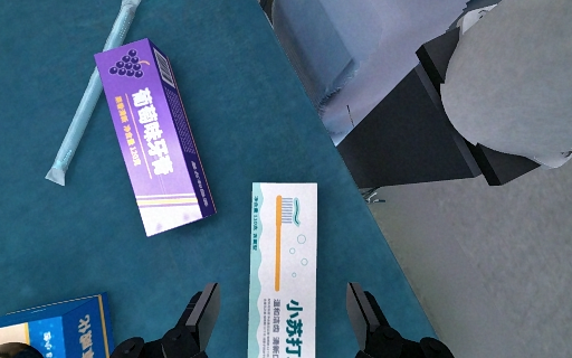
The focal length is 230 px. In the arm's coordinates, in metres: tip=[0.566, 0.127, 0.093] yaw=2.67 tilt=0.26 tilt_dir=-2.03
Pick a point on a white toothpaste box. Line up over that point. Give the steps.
White toothpaste box: pixel (294, 283)
Going straight down, the gripper lands at: (284, 269)
Gap right in the picture ~ 0.009 m
Gap up in the picture ~ -0.012 m
Picture right, in the arm's axes = (cos(yaw), sin(yaw)) = (cos(2.67), sin(2.67)) = (-0.891, 0.454)
Picture up, in the arm's axes = (-sin(yaw), cos(yaw)) = (-0.454, -0.891)
Move = gap right * picture right + gap up * picture up = 0.009 * (-0.891, 0.454) + (-0.012) * (-0.454, -0.891) = (-0.003, 0.015) m
New position = tip + move = (0.566, 0.127) + (-0.003, 0.015) = (0.563, 0.142) m
Distance to move = sqrt((-0.003)**2 + 0.015**2) = 0.015 m
Lined up before moving (within 0.02 m)? 0.015 < 0.02, so yes
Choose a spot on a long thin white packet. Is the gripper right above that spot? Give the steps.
Long thin white packet: pixel (80, 113)
Going straight down, the gripper lands at: (284, 269)
Gap right in the picture ~ -0.217 m
Gap up in the picture ~ 0.152 m
Picture right, in the arm's axes = (cos(yaw), sin(yaw)) = (cos(2.67), sin(2.67)) = (-0.891, 0.454)
Picture up, in the arm's axes = (-sin(yaw), cos(yaw)) = (-0.454, -0.891)
Move = gap right * picture right + gap up * picture up = -0.217 * (-0.891, 0.454) + 0.152 * (-0.454, -0.891) = (0.124, -0.234) m
New position = tip + move = (0.566, 0.127) + (0.124, -0.234) = (0.690, -0.107) m
Distance to move = sqrt(0.124**2 + (-0.234)**2) = 0.265 m
Lined up (within 0.02 m)? 0.265 >= 0.02, so no
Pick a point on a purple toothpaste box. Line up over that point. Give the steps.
Purple toothpaste box: pixel (172, 152)
Going straight down, the gripper lands at: (284, 269)
Gap right in the picture ~ -0.104 m
Gap up in the picture ~ 0.105 m
Picture right, in the arm's axes = (cos(yaw), sin(yaw)) = (cos(2.67), sin(2.67)) = (-0.891, 0.454)
Picture up, in the arm's axes = (-sin(yaw), cos(yaw)) = (-0.454, -0.891)
Move = gap right * picture right + gap up * picture up = -0.104 * (-0.891, 0.454) + 0.105 * (-0.454, -0.891) = (0.045, -0.141) m
New position = tip + move = (0.566, 0.127) + (0.045, -0.141) = (0.611, -0.014) m
Distance to move = sqrt(0.045**2 + (-0.141)**2) = 0.148 m
Lined up before moving (within 0.02 m)? 0.148 >= 0.02, so no
